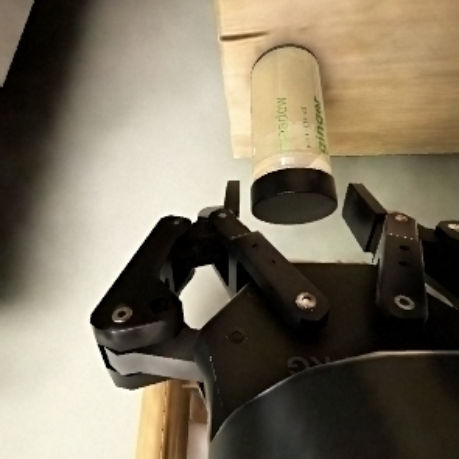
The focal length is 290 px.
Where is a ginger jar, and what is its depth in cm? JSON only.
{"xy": [296, 123], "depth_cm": 15.9}
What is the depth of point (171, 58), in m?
0.38
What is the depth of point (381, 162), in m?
0.30
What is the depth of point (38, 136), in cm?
34.6
